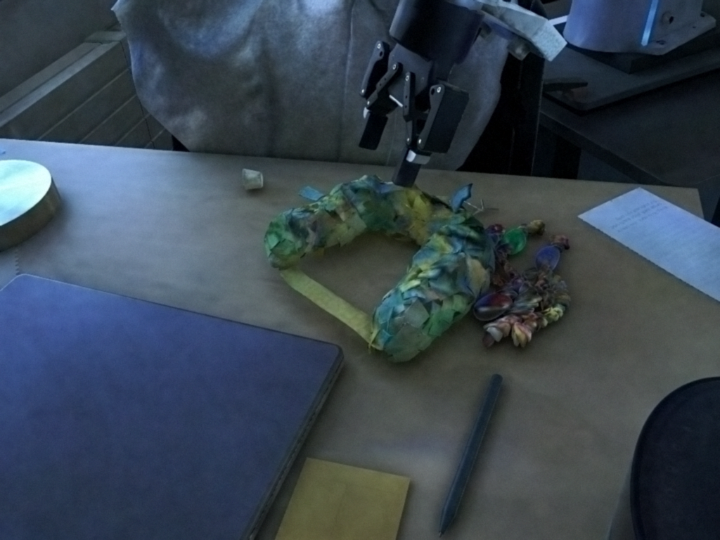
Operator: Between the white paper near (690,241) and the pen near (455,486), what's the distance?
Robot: Around 14.5 inches.
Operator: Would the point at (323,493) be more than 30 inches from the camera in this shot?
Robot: No.
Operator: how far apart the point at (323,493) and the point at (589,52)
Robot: Around 31.6 inches.
